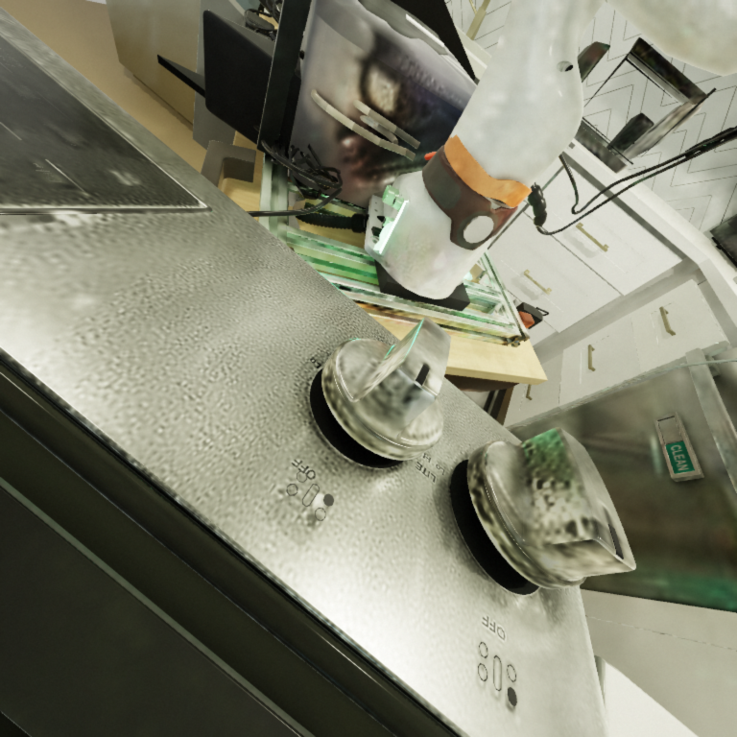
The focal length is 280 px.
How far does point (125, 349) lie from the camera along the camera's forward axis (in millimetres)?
81

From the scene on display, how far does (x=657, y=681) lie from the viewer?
433mm

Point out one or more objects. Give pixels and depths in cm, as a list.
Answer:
- range knob [558,504]: 8.9 cm

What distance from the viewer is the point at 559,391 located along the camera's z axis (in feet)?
3.678

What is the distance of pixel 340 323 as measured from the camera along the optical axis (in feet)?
0.486

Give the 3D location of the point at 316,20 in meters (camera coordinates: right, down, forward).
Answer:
(-0.060, -0.399, 0.319)

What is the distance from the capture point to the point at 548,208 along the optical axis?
108.6 cm

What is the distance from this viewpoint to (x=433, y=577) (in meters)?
0.087

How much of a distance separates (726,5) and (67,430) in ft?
1.309

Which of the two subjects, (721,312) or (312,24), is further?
(721,312)

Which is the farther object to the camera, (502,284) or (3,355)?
(502,284)

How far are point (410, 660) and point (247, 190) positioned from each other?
54.6cm

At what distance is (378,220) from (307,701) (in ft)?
1.596

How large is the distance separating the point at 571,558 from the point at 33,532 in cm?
12.0

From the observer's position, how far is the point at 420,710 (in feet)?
0.225

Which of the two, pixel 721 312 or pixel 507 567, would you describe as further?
pixel 721 312

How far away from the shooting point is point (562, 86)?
0.238 meters

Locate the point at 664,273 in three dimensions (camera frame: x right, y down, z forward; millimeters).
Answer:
(1109, -354, 1044)
